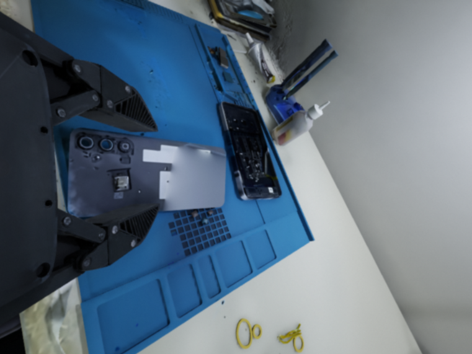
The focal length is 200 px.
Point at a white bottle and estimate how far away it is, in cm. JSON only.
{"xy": [295, 127], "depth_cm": 33.0}
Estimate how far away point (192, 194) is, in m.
0.22
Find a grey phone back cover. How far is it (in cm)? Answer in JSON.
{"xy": [172, 180], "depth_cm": 20.5}
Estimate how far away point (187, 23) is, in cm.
35.6
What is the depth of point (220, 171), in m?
0.24
